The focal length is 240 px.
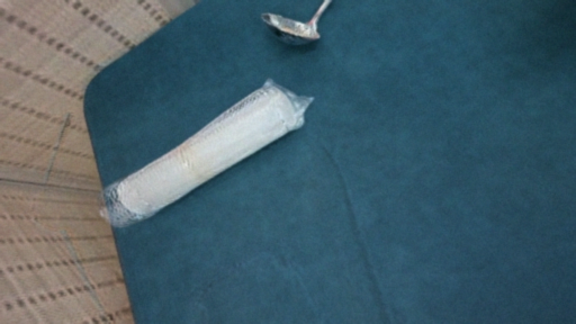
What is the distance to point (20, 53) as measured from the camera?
340 millimetres

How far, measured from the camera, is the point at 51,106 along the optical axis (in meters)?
0.41

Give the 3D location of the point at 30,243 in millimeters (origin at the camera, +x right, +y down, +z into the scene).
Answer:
(-400, 127, 379)

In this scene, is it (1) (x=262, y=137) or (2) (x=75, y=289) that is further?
(2) (x=75, y=289)

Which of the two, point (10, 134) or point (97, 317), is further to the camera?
point (10, 134)

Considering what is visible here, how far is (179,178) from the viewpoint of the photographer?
0.846ft

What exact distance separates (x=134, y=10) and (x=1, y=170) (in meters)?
0.41

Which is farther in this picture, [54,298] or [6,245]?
[6,245]

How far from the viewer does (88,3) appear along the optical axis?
33.4cm

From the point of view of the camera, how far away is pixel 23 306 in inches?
11.26

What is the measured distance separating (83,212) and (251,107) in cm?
53.0

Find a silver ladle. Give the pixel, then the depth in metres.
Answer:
(289, 26), 0.318 metres

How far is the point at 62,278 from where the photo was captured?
1.149ft

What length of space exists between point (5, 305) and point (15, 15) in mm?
350

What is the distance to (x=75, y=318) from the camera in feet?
1.00

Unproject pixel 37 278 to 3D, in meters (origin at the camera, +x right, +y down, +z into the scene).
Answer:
(-0.339, 0.158, 0.330)

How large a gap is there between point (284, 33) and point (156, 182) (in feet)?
0.69

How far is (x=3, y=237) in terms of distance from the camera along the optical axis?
36.2 centimetres
